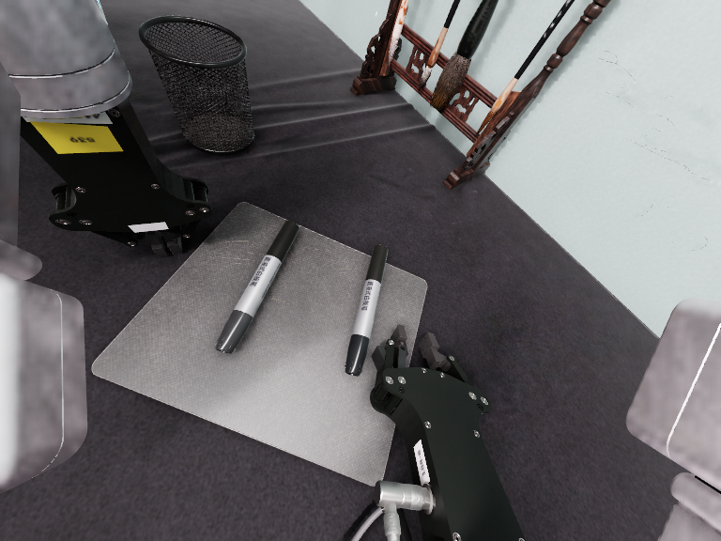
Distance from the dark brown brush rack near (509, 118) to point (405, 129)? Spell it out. One hundred seventy-three millimetres.
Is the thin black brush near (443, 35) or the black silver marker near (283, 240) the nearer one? The black silver marker.
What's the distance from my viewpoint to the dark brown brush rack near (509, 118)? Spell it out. Three hundred sixteen millimetres.
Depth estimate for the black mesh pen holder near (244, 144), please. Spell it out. Three hundred four millimetres.
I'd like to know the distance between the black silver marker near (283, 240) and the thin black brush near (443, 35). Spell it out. Three hundred fifty-four millimetres.
